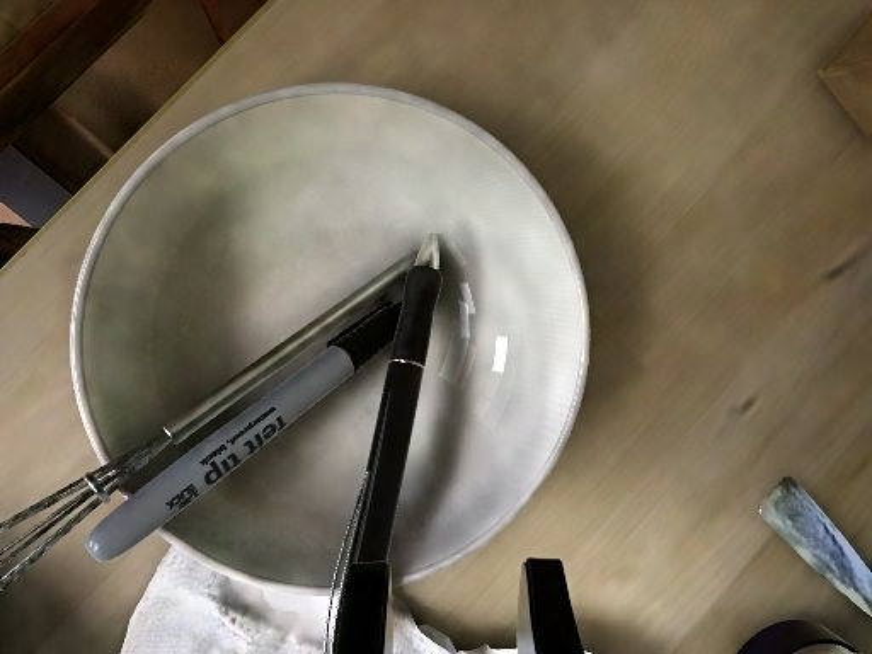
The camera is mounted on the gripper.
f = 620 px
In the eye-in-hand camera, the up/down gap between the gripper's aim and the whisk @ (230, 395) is 0.4 centimeters up.
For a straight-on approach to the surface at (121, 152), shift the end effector 10.7 centimeters to the left and 6.0 centimeters up.
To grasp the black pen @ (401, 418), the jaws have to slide left.
